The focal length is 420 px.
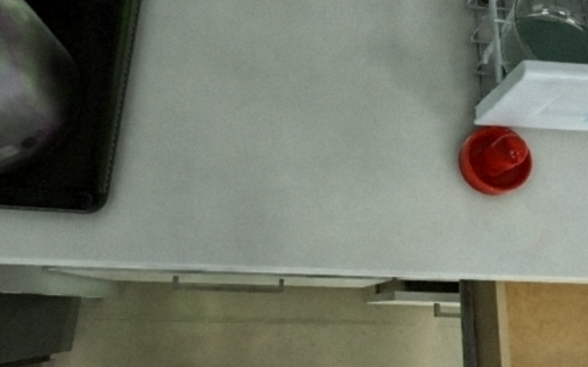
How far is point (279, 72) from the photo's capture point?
48.4 centimetres

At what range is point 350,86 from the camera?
0.483m

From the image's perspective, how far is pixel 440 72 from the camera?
1.616 feet

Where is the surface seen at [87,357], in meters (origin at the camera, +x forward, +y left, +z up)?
(1.163, 0.563, -0.480)

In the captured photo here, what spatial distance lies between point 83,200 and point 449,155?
1.246 ft

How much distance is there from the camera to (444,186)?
453 mm

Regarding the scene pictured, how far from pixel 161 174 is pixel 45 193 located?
105mm

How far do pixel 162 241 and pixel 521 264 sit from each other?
374mm

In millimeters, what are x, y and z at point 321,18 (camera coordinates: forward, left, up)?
(507, -35, 193)

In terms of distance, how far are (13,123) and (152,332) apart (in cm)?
95.7

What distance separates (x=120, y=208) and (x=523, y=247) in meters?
0.424

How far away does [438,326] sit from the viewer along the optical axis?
47.79 inches

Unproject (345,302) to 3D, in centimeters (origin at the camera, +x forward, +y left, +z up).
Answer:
(122.6, -15.9, -35.7)

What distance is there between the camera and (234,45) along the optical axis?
0.492 metres

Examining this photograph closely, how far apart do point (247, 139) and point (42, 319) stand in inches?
33.81

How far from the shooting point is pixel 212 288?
885mm

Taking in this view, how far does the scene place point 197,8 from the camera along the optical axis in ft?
1.652

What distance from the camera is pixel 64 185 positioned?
0.424 meters
